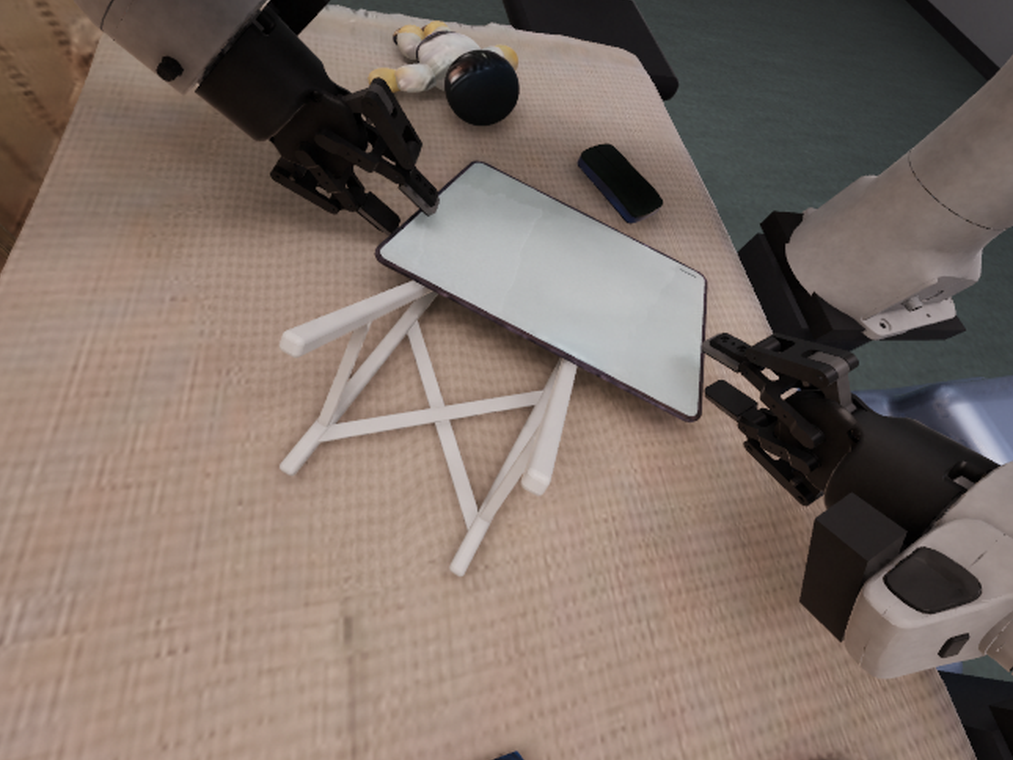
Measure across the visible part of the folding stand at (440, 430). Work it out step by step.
Physical size ≈ 15.1 cm
Edge pixels: (279, 347), (547, 486)
Size in the image = √((547 − 279)² + (486 − 347)²) = 302 px
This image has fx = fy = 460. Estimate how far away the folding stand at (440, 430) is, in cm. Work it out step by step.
Depth = focal length × physical size ÷ size in the image = 460 × 15.1 ÷ 302 = 23.0 cm
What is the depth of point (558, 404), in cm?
29.2
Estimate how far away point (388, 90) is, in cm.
32.0
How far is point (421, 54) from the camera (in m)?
0.544
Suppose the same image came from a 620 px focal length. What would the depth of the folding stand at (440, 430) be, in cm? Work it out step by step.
Depth = focal length × physical size ÷ size in the image = 620 × 15.1 ÷ 302 = 31.0 cm
